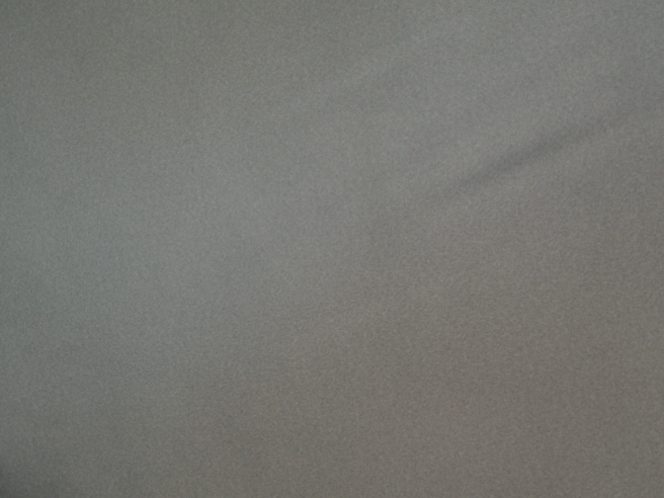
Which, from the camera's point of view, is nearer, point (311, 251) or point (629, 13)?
point (629, 13)

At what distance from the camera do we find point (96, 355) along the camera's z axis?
590 mm

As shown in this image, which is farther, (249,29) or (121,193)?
(121,193)

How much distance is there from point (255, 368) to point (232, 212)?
0.339 ft

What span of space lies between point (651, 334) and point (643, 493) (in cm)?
8.7

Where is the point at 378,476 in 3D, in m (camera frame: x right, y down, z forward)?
(0.029, 0.141, 0.489)

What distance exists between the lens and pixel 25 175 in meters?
0.618

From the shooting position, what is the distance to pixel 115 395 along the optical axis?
0.583 metres

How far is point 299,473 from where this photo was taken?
0.514 m

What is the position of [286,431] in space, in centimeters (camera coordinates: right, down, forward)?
(-3.0, 11.9, 51.8)

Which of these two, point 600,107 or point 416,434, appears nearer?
point 600,107

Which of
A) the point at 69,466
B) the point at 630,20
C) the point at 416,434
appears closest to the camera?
the point at 630,20

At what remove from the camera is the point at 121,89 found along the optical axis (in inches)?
22.63

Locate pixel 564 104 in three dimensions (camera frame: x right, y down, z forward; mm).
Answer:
(128, -80, 435)

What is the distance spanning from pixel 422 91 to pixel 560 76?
0.081 meters

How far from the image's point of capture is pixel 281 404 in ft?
1.705

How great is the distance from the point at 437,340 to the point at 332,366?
73mm

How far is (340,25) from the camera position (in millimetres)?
497

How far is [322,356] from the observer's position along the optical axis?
1.658 ft

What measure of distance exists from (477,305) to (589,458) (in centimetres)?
10.5

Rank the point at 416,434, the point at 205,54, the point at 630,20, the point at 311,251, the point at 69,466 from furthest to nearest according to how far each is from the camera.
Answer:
the point at 69,466 → the point at 205,54 → the point at 311,251 → the point at 416,434 → the point at 630,20

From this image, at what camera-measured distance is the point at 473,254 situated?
0.459 meters

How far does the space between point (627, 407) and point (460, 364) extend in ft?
0.317
